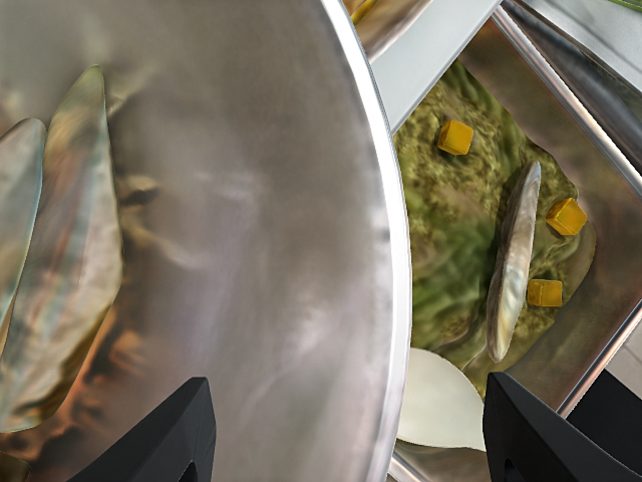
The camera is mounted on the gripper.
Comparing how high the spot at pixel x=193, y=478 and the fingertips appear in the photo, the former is lower.
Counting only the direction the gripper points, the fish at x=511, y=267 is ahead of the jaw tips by 221 millimeters.
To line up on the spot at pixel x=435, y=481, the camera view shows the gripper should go down.
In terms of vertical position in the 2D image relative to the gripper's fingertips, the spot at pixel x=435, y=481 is further down.
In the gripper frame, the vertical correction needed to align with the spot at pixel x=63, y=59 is 36 millimeters up.
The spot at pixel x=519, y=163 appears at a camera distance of 405 millimeters.
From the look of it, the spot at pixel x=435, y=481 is 376 millimeters from the camera.
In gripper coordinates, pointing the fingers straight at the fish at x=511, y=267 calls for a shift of 103 millimeters to the right and 104 millimeters down.
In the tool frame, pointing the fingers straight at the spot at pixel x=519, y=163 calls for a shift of 125 millimeters to the right and 70 millimeters down.
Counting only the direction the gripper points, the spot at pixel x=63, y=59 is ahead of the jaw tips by 122 millimeters.
